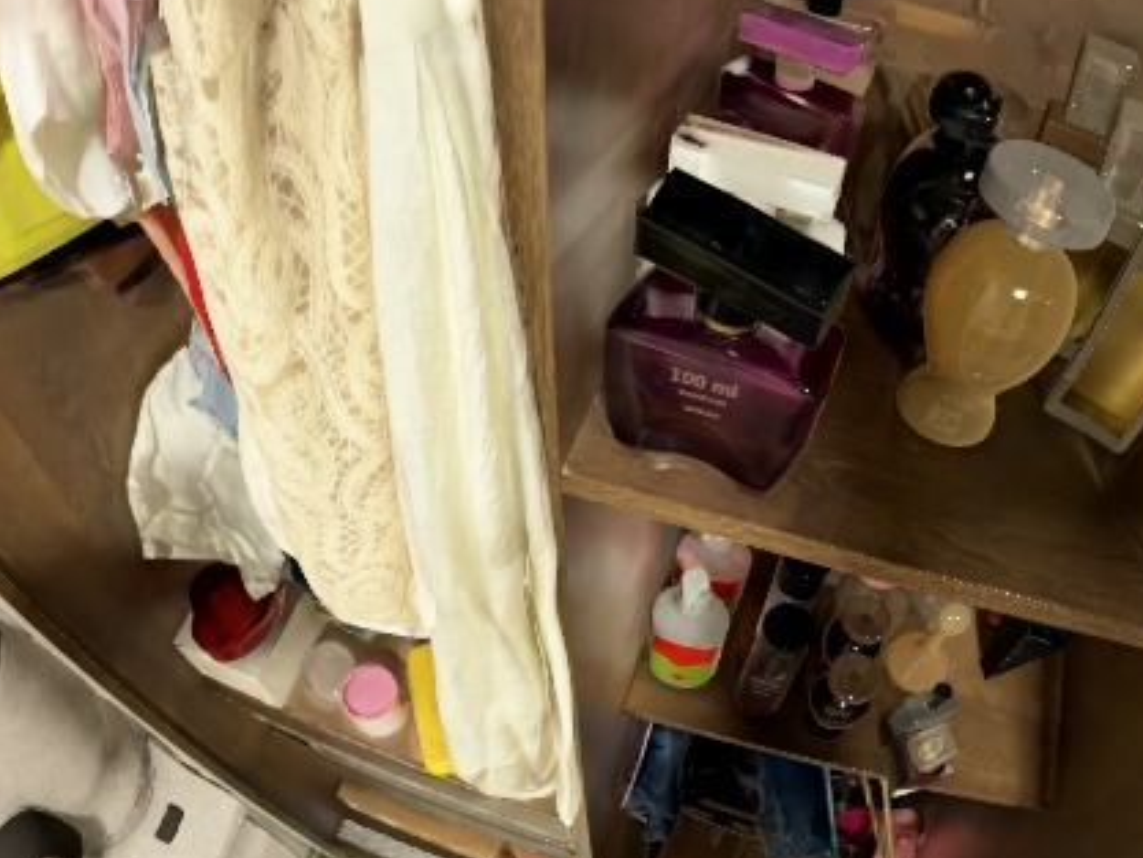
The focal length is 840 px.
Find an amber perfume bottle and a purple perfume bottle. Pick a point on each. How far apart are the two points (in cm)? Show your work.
Amber perfume bottle: pixel (1001, 302), depth: about 28.4 cm
Purple perfume bottle: pixel (716, 390), depth: about 29.6 cm
Gap in the image plane: about 10.8 cm
Depth gap = 29.6 - 28.4 = 1.2 cm
Straight-line distance = sqrt(gap in the image plane^2 + depth gap^2) = sqrt(10.8^2 + 1.2^2) = 10.9 cm
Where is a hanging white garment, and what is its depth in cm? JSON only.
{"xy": [459, 190], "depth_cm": 20.8}
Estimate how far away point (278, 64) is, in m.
0.233
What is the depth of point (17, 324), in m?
0.546
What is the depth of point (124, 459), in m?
0.721
